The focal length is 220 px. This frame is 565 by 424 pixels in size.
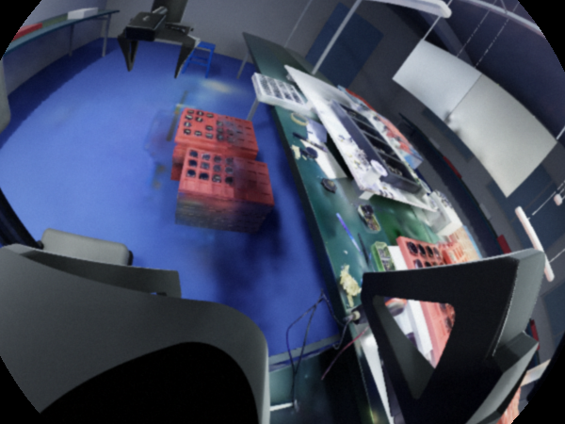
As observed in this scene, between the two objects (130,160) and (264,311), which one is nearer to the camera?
(264,311)

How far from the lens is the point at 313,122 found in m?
0.911

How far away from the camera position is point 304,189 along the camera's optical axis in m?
0.584

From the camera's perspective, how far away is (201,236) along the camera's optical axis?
1.163 m

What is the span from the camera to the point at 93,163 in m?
1.041

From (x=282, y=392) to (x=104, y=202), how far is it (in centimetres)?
127.2

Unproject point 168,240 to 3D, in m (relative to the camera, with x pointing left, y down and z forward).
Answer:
(0.611, 0.156, 1.049)

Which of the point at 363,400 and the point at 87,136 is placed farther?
the point at 87,136

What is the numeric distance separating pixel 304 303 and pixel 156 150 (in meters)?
1.452

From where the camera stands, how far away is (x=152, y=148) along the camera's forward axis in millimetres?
1357

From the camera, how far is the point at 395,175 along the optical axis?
2.142 ft

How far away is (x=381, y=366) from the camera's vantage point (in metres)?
0.340

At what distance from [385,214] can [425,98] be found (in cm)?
43.4

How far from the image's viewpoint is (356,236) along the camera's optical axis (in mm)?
560

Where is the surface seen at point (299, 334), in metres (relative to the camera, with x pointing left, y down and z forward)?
(-0.097, 0.667, 1.062)

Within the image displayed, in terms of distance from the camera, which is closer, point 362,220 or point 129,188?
point 362,220

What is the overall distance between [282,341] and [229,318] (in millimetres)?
1183
